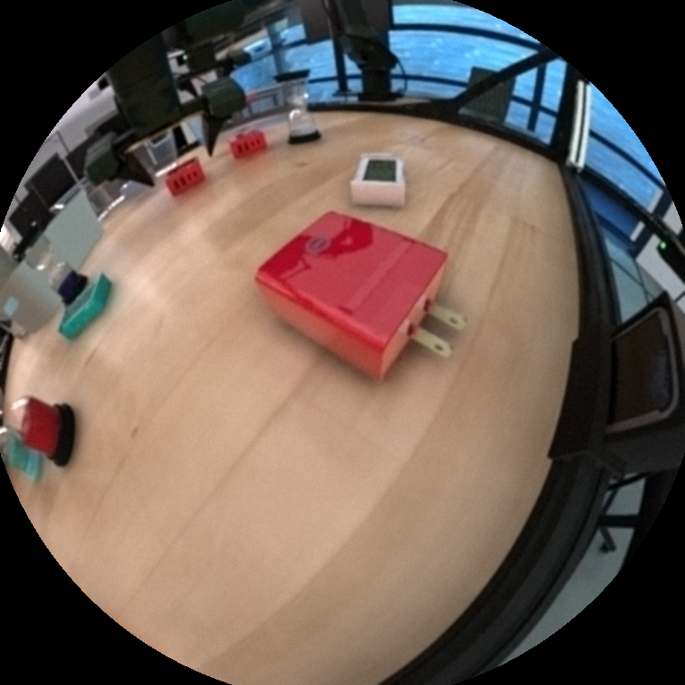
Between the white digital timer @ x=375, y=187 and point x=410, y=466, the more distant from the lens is the white digital timer @ x=375, y=187.
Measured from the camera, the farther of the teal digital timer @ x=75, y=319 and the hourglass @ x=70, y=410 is the teal digital timer.
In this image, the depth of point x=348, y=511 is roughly 67 mm.
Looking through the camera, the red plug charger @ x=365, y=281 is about 75 mm away.
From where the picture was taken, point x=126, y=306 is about 129 mm away.
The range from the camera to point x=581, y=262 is 100 mm.
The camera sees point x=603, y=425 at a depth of 45 mm.
